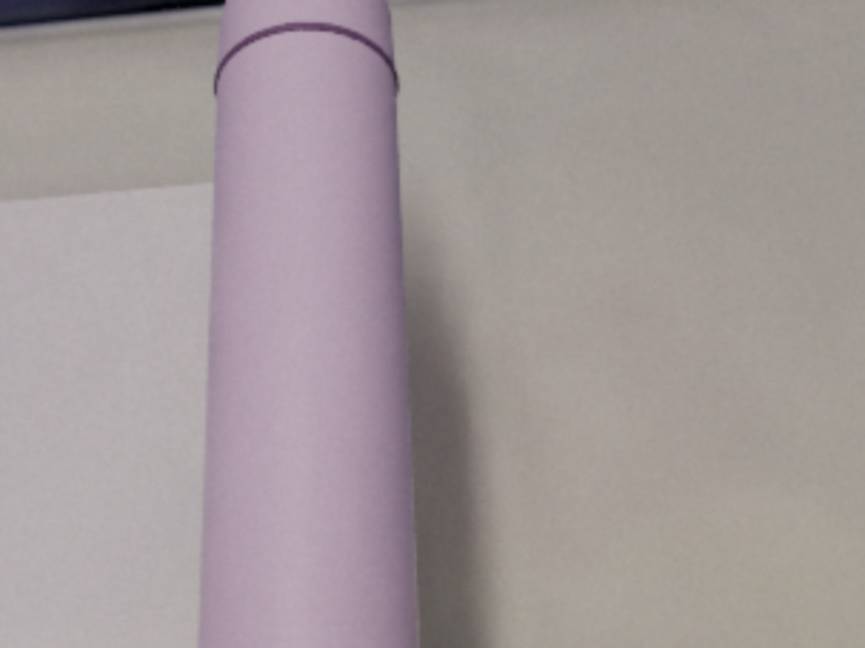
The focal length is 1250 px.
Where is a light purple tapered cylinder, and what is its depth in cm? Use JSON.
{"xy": [289, 540], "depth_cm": 11.5}
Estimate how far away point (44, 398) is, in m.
0.265
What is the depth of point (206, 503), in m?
0.124
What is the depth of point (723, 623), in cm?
23.5
